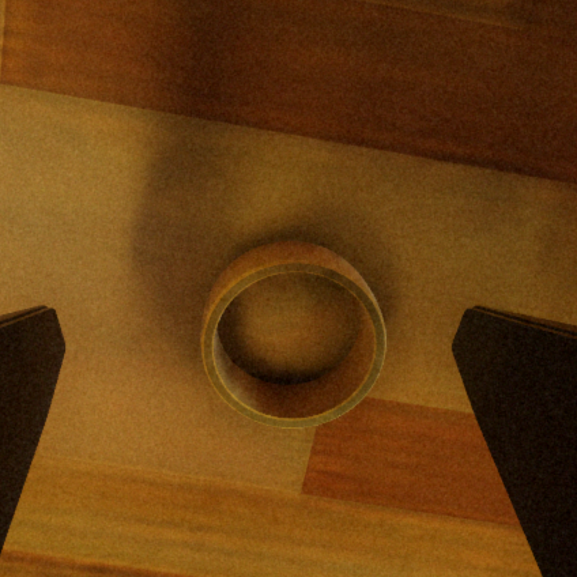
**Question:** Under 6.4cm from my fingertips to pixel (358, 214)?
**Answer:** yes

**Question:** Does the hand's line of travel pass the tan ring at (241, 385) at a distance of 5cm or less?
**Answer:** yes

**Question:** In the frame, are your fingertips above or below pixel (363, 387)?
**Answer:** above

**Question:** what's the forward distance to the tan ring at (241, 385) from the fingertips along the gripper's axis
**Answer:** 0.9cm

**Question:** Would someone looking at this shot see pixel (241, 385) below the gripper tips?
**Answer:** yes

